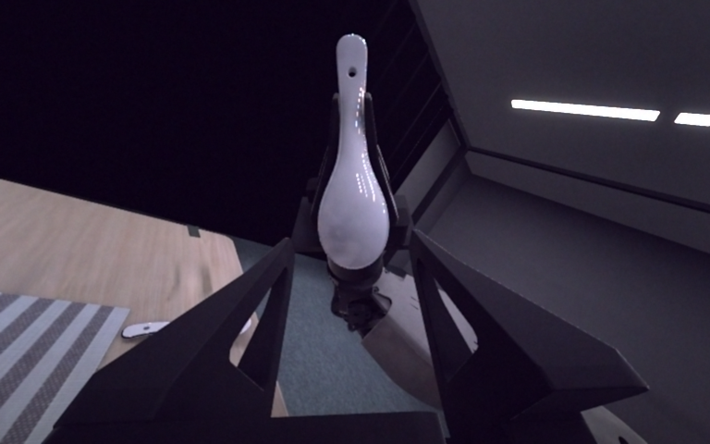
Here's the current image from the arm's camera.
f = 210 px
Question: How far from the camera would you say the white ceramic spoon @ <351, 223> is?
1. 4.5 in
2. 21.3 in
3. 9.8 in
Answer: 1

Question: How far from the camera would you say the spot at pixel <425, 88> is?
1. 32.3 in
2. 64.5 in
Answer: 2

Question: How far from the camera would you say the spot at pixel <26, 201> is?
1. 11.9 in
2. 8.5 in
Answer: 1

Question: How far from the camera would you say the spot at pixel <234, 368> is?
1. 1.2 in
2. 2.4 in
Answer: 2

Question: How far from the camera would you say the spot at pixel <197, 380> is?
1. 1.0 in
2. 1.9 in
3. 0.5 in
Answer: 2

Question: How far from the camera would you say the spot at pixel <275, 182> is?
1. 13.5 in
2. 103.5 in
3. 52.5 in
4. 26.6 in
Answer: 3

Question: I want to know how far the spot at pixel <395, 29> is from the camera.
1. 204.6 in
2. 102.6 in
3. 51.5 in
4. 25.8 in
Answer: 3

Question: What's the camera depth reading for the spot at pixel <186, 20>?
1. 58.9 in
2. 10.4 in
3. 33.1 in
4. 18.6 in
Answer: 3

